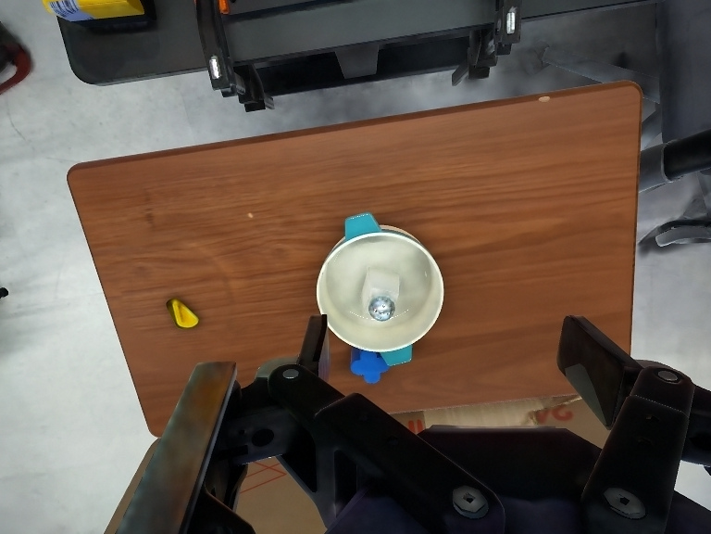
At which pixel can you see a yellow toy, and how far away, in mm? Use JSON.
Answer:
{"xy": [177, 310], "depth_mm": 477}

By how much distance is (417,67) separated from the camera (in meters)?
1.044

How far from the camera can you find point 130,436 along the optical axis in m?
1.466

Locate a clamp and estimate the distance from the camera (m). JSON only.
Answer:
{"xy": [209, 35], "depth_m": 0.368}

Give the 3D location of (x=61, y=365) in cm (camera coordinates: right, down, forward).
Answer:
(-97.3, 32.6, 138.7)

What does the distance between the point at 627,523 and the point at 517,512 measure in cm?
1.7

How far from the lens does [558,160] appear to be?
0.430 m

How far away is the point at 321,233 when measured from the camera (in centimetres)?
45.8

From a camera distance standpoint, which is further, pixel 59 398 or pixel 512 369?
pixel 59 398

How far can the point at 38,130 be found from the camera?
3.816 ft

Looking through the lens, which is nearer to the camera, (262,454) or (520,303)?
(262,454)

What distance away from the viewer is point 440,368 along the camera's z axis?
0.500 m

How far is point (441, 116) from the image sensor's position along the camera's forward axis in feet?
1.382

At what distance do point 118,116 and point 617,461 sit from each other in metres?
1.351

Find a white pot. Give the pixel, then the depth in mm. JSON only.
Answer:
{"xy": [364, 332], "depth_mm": 459}

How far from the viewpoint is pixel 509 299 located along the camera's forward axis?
47.4cm

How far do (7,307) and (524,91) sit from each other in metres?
1.669

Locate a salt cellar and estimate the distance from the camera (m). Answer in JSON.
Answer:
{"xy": [376, 299], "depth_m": 0.397}

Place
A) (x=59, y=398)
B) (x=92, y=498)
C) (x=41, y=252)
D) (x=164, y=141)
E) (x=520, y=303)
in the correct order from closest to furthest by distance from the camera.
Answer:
(x=520, y=303)
(x=164, y=141)
(x=41, y=252)
(x=59, y=398)
(x=92, y=498)

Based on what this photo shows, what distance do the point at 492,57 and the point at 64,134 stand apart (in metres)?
1.210

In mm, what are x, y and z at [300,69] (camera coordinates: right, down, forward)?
(-139, -498, 1057)
